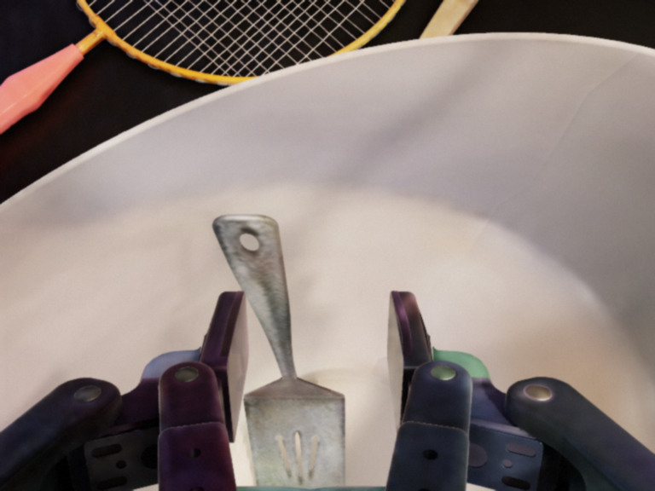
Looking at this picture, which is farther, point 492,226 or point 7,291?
point 492,226

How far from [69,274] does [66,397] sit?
78mm

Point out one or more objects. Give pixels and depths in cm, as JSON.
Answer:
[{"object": "metal slotted spatula", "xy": [260, 275], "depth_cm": 24.7}, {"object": "badminton racket", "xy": [17, 87], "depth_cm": 49.6}]

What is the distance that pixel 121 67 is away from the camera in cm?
52.8

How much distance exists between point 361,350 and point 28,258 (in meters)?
0.253

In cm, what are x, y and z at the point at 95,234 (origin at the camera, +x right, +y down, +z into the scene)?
(-6.6, -0.3, 19.7)

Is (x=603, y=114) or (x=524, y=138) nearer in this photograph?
(x=603, y=114)

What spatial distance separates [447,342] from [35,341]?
0.202 metres

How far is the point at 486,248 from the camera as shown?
260 mm

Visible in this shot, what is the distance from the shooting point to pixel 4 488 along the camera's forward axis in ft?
0.364

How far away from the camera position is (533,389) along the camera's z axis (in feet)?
0.437

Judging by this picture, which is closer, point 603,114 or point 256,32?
point 603,114

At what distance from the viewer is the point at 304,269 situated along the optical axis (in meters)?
0.290

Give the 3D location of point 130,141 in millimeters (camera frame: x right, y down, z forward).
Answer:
(-50, -26, 174)

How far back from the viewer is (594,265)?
229 millimetres

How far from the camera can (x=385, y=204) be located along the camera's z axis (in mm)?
245

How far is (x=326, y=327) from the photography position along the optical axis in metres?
0.368
